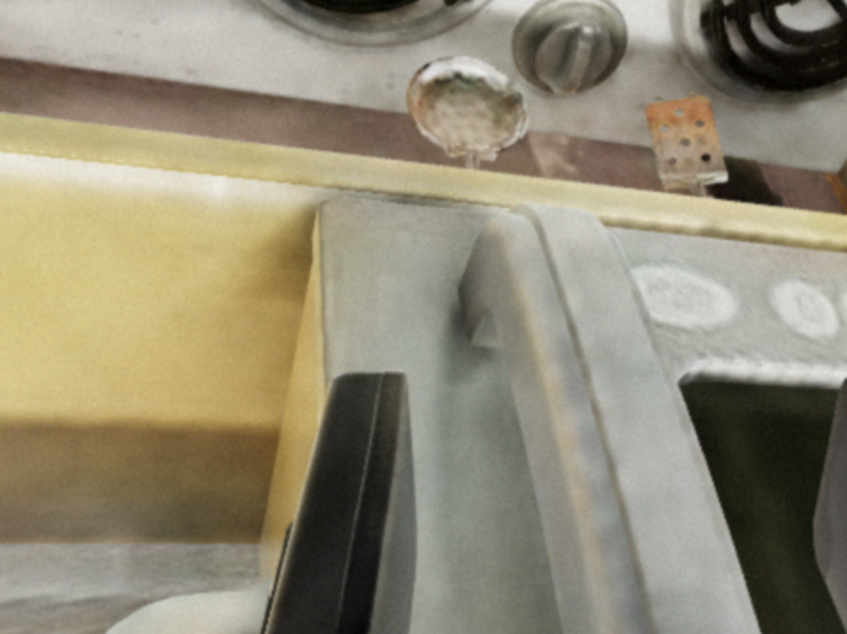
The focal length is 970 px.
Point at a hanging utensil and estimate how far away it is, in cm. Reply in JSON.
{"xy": [485, 110], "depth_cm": 38.1}
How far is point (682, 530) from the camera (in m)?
0.108
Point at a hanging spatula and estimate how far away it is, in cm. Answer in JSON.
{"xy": [700, 107], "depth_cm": 41.0}
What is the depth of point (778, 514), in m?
0.166
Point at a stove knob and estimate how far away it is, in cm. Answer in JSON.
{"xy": [565, 63], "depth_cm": 43.7}
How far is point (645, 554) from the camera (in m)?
0.105
